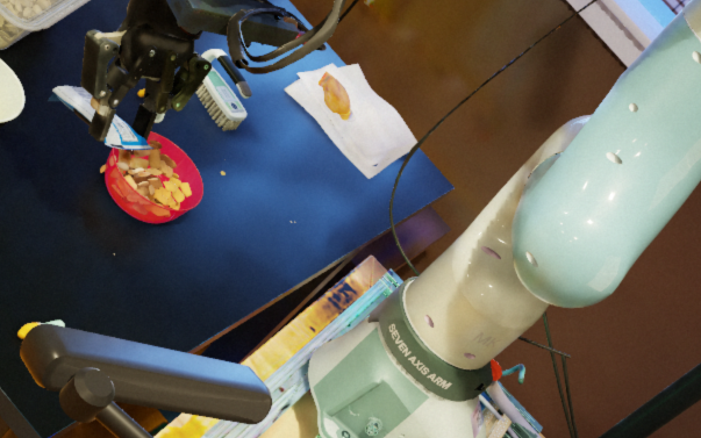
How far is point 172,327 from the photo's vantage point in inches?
50.08

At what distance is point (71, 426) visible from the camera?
3.666 feet

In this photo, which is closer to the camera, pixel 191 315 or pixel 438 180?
pixel 191 315

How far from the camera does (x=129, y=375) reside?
2.288 ft

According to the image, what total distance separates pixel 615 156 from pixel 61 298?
1.894 feet

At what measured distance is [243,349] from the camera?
2060 mm

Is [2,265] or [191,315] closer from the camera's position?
[2,265]

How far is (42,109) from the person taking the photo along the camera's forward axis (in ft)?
4.465

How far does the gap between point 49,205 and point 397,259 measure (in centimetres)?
101.4

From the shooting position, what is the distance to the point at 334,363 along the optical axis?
3.936ft

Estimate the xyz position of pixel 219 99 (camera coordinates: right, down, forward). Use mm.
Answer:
(-175, -159, 1555)

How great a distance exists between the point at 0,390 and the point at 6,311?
3.62 inches

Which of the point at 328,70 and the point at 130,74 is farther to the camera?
the point at 328,70

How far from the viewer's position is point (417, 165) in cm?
184.8

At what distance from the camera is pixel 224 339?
2.074 metres

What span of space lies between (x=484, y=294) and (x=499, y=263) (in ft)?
0.116

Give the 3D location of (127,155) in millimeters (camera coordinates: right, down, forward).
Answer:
(-260, -74, 1360)
